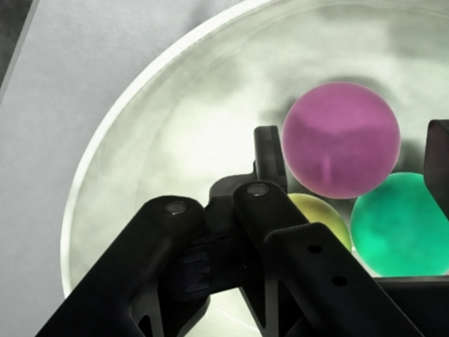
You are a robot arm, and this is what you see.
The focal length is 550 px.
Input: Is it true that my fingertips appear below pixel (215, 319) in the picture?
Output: no
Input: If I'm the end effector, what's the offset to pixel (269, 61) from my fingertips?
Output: 0.9 in to the left; 0.8 in up; 1.0 in forward
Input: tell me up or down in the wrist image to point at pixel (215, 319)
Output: down
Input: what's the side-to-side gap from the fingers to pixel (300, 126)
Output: 0.6 in to the left
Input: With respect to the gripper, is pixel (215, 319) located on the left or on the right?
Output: left
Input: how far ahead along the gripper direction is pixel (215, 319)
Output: ~0.5 in
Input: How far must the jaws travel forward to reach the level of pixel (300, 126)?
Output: ~0.2 in
